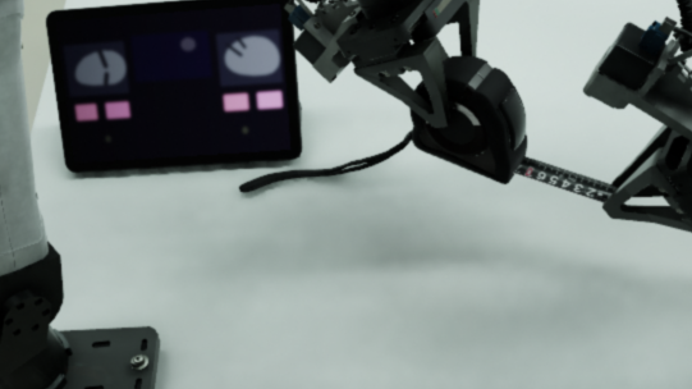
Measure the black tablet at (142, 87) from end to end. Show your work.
Real size ≈ 22.8 cm
Opposite edges: (55, 94), (296, 75)
Apparent size = √((296 - 55)² + (94 - 75)²) = 242 px
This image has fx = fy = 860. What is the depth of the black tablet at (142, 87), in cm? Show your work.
Depth = focal length · real size / apparent size = 860 · 22.8 / 242 = 81.0 cm
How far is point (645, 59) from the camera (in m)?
0.55
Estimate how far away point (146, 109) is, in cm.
80.2
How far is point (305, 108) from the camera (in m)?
0.85
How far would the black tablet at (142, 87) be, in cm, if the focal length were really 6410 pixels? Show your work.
Depth = focal length · real size / apparent size = 6410 · 22.8 / 242 = 603.9 cm
